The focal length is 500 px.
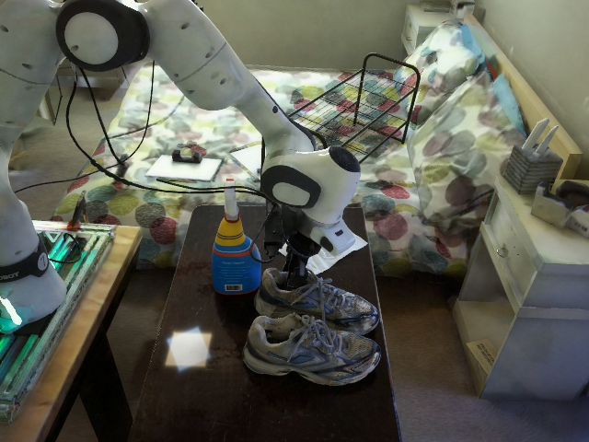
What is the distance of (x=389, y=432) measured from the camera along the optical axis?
913 millimetres

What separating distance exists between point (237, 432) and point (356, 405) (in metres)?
0.23

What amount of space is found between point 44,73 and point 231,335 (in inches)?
24.24

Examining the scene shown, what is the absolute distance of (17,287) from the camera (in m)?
0.95

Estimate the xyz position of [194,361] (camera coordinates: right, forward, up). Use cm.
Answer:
(-20.3, 102.6, -28.5)

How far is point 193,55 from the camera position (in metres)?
0.76

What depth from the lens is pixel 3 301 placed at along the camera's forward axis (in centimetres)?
94.4

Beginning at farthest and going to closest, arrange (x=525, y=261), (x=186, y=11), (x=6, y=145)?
(x=525, y=261) > (x=6, y=145) > (x=186, y=11)

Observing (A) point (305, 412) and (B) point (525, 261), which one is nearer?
(A) point (305, 412)

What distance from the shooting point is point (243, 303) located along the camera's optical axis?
1153 mm

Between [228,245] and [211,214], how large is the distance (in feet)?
1.14

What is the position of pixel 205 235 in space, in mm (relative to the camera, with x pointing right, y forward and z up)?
(-236, 1343, -38)

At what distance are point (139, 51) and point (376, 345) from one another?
0.68 meters

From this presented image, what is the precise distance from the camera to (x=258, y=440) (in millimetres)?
896

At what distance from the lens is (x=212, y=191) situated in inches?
41.20

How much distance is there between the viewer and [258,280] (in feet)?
3.83

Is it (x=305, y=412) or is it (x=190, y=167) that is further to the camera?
(x=190, y=167)
